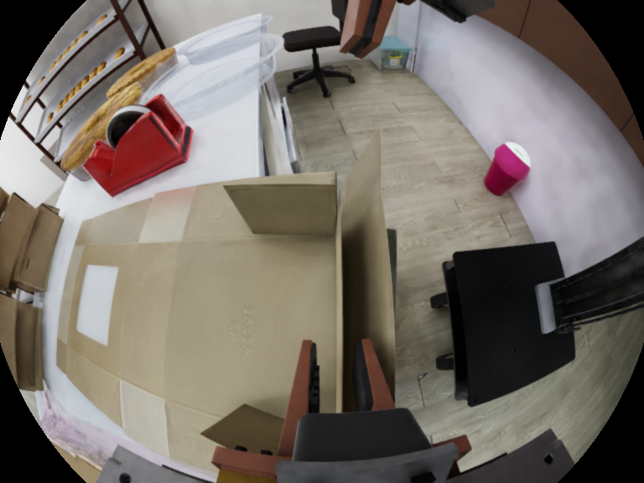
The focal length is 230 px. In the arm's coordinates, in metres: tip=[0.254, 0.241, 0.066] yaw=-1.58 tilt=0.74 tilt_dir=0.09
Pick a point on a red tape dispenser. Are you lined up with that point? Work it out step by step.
Red tape dispenser: pixel (146, 137)
Where the gripper would land, going straight down: (337, 354)
Gap right in the image: about -0.224 m
Gap up in the image: about 0.212 m
Image right, in the arm's axes = (cos(yaw), sin(yaw)) = (cos(-1.58), sin(-1.58)) = (-0.009, -1.000)
Image up, in the arm's axes = (-sin(yaw), cos(yaw)) = (1.000, -0.009)
Move = gap right * image right + gap up * image up = -0.224 * (-0.009, -1.000) + 0.212 * (1.000, -0.009) = (0.214, 0.222) m
Goal = tip + move = (0.254, 0.241) + (0.214, 0.222) = (0.468, 0.463) m
Distance to move = sqrt(0.214^2 + 0.222^2) = 0.308 m
Lined up (within 0.02 m)? 0.308 >= 0.02, so no
